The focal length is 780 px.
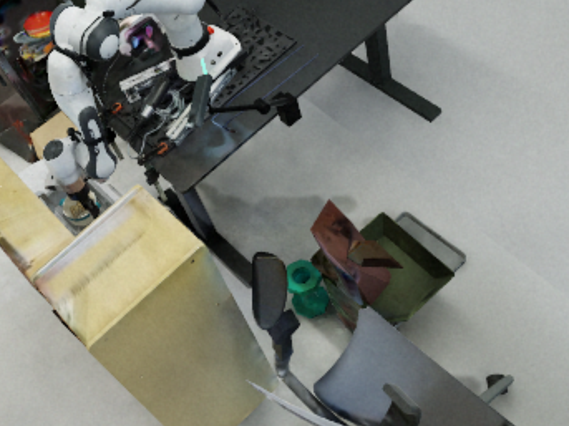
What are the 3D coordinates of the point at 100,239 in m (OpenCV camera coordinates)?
(-0.484, 0.071, 2.024)

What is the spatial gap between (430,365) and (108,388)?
127.6cm

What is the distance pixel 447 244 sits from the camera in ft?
9.696

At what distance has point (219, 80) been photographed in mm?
2503

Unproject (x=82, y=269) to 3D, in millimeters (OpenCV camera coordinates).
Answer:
(-522, 147, 1986)

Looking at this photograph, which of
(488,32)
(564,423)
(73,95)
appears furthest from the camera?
(488,32)

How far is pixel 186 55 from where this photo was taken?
2409mm

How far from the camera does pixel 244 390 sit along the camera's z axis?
8.592ft

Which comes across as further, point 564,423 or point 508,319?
point 508,319

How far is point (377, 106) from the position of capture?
11.024 ft

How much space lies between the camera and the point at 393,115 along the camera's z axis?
3322 millimetres

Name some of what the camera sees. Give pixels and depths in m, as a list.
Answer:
- chair [392, 411]: 2.133 m

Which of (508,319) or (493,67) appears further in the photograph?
(493,67)

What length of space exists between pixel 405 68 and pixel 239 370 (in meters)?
1.608

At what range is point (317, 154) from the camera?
3.286 meters

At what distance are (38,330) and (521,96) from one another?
2.161m

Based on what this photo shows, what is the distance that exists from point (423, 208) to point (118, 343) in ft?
4.981

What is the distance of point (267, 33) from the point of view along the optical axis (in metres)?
2.627
